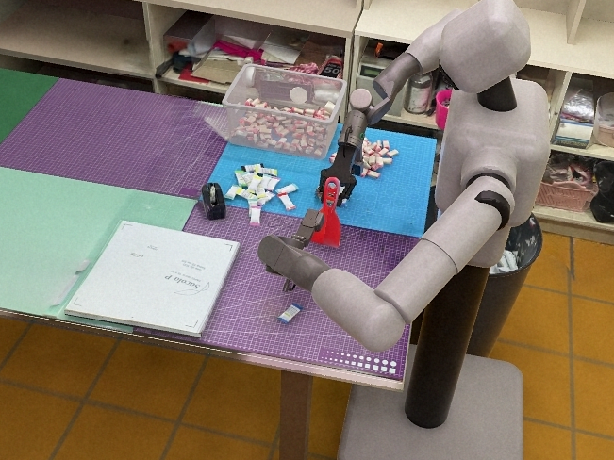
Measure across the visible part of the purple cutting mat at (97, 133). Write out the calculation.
Physical size ≈ 59.2 cm
Opposite edges: (21, 120), (221, 154)
Size in pixels = √((221 − 21)² + (154 − 120)²) = 203 px
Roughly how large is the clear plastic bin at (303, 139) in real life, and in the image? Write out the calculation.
Physical size ≈ 32.8 cm
Opposite edges: (222, 100), (337, 120)
Size in pixels = √((337 − 222)² + (120 − 100)²) = 117 px
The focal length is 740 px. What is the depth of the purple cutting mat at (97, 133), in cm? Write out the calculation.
Distance from the camera = focal length × physical size / size in pixels = 740 × 59.2 / 203 = 215.8 cm
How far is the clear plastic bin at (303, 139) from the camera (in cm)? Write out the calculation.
Distance from the camera = focal length × physical size / size in pixels = 740 × 32.8 / 117 = 207.5 cm
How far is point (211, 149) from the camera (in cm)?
209.4
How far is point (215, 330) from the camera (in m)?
1.62
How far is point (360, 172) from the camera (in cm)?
191.0
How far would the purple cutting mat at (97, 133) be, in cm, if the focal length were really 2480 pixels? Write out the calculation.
Distance from the camera = focal length × physical size / size in pixels = 2480 × 59.2 / 203 = 723.2 cm
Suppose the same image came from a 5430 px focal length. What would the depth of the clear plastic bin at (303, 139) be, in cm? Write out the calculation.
Distance from the camera = focal length × physical size / size in pixels = 5430 × 32.8 / 117 = 1522.3 cm
